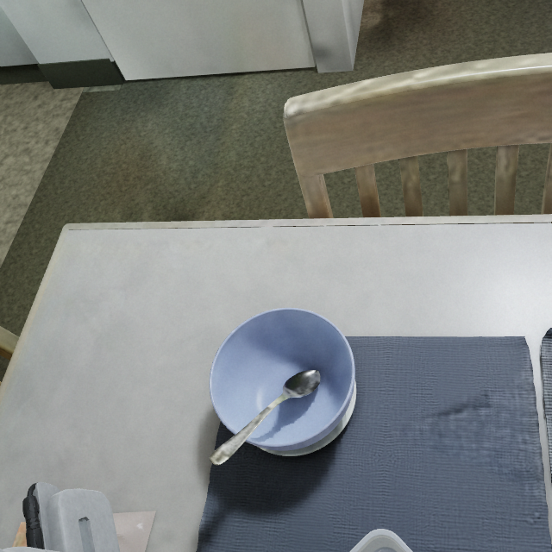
How far back from the lens is the spot at pixel (235, 387), in inches?
Answer:
26.2 in
What is the distance between the camera and the spot at pixel (513, 542), in inches?
Answer:
22.0 in
Given the spot at pixel (66, 205) and the silver spoon at (298, 384), return the one farther from the camera.
Answer:
The spot at pixel (66, 205)
farther from camera: the chair at (506, 107) than the spot at pixel (147, 185)? Write 1 for yes and 0 for no.
Answer:
0
Where along the depth axis is the spot at pixel (219, 84), counting from the camera, in inches?
Answer:
85.9 in
How far is the spot at pixel (548, 468) away from the chair at (506, 107), in inches?
Answer:
16.2 in
Work out how far the spot at pixel (548, 468) is from the camera's viewpoint. Use inches.
Answer:
23.1 in
How far is it from the spot at pixel (147, 185) over to the spot at pixel (219, 84), in inches?
Answer:
19.0 in
